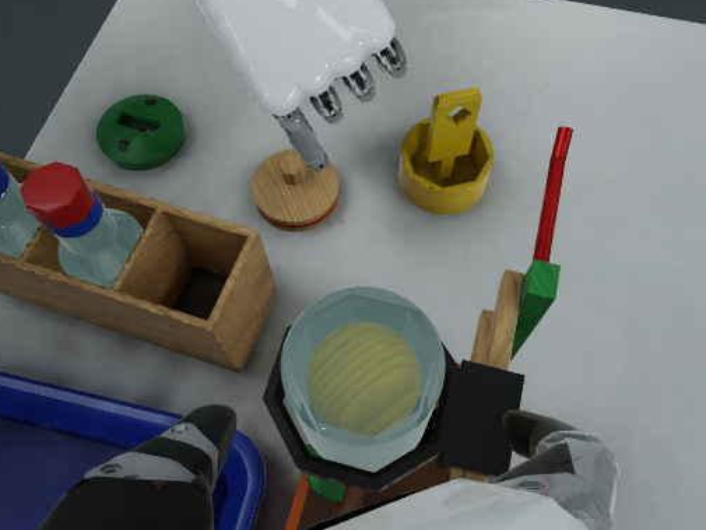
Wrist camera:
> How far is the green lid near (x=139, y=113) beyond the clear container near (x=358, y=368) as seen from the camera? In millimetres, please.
about 297 mm
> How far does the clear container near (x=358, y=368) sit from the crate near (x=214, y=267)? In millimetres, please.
about 258 mm
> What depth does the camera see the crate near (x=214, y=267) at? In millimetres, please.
about 420 mm
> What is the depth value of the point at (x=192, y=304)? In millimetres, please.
about 419 mm
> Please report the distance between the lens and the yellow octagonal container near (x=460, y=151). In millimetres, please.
about 435 mm
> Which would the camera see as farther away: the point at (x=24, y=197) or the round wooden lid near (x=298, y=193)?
the round wooden lid near (x=298, y=193)
